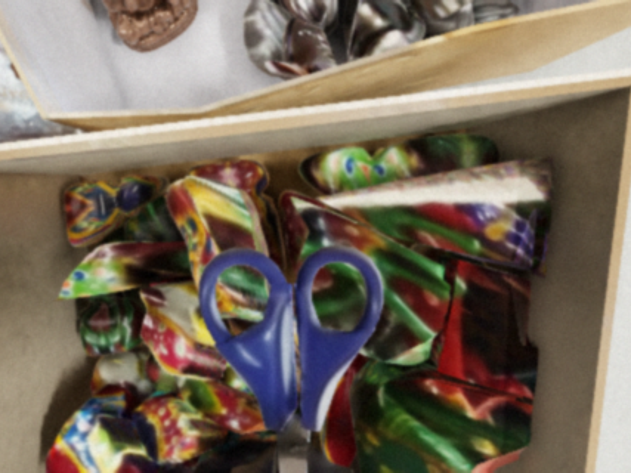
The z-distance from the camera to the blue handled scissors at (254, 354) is 13.0 cm.
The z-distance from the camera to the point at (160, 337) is 22.1 cm.
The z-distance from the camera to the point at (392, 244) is 20.6 cm.
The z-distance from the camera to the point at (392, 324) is 21.5 cm.
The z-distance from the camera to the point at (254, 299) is 18.7 cm.
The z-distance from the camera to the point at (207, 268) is 12.9 cm.
